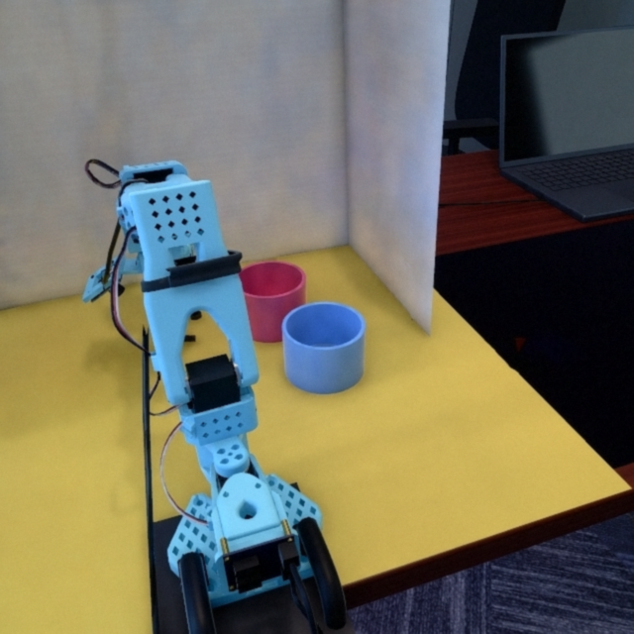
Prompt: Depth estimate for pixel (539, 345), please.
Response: 612 mm

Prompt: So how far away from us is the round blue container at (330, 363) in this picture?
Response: 532 mm

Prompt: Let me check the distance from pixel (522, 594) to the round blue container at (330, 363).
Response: 896 mm

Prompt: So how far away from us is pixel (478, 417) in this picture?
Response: 524 mm

